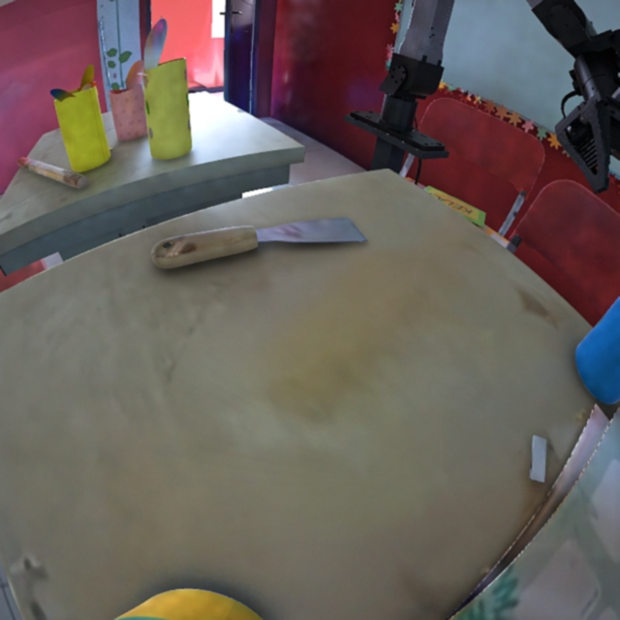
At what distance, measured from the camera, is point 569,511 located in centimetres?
11.5

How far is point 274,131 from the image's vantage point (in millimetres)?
480

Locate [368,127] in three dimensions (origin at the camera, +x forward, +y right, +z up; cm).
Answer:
(51.8, 10.9, 34.0)

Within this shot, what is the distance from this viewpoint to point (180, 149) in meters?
0.380

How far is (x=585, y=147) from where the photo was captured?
181mm

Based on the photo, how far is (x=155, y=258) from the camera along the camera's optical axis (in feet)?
0.718

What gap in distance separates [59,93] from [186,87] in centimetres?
18.2

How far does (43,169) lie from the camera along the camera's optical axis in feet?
1.146

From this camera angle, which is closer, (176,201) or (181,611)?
(181,611)

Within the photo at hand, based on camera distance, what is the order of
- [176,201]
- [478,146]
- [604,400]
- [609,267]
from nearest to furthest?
[604,400], [176,201], [609,267], [478,146]

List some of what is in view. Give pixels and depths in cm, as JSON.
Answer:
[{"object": "bright yellow cup", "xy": [86, 150], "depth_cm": 34.1}, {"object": "metal scraper", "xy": [174, 247], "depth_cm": 22.3}, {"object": "pale yellow cup", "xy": [166, 130], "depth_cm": 34.7}, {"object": "small pale rectangle", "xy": [538, 469], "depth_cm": 14.3}]

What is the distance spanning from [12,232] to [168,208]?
0.738 feet

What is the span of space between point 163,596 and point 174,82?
18.68 inches

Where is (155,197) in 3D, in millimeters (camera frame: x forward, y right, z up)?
(370, -206, 150)

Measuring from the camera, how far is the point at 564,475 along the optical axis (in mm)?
137

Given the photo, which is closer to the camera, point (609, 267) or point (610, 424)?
point (610, 424)

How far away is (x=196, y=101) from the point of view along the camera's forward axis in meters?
0.652

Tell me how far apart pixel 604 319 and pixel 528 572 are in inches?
7.69
